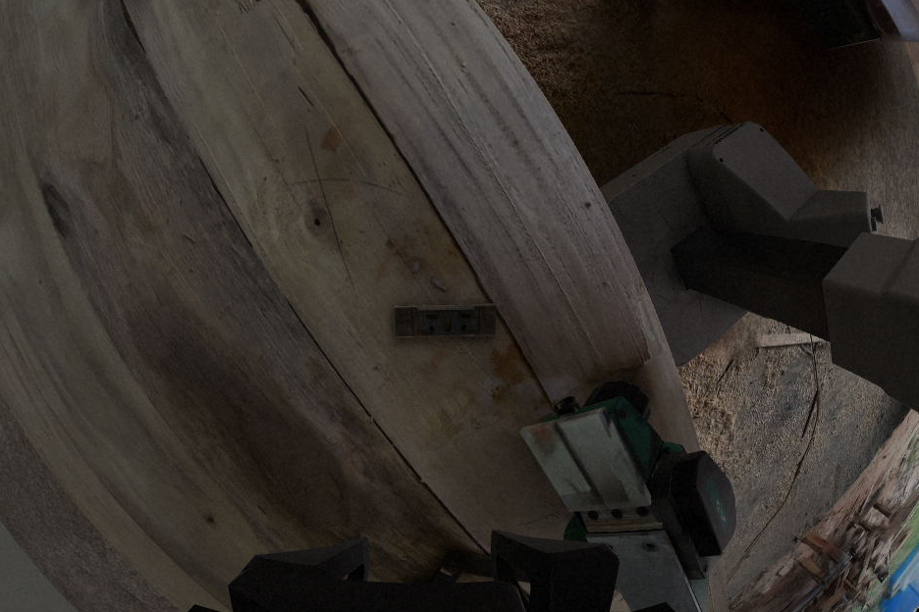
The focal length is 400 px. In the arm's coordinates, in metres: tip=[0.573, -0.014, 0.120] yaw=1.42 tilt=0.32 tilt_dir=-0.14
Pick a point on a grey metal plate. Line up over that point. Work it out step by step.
Grey metal plate: at (438, 320)
Where the gripper would land: (428, 377)
Error right in the picture ≈ 0.007 m
Error up in the picture ≈ 0.052 m
Picture right, in the arm's axes = (cos(yaw), sin(yaw)) = (cos(1.42), sin(1.42)) = (0.150, 0.989)
Picture up, in the arm's axes = (-sin(yaw), cos(yaw)) = (-0.989, 0.150)
Move = error right × picture right + error up × picture up = 0.007 × (0.150, 0.989) + 0.052 × (-0.989, 0.150) = (-0.050, 0.015) m
New position = tip + move = (0.573, -0.014) + (-0.050, 0.015) = (0.523, 0.001) m
Length of the move = √((-0.050)² + 0.015²) = 0.052 m
Lined up to begin with (within 0.02 m)? 0.052 ≥ 0.02, so no
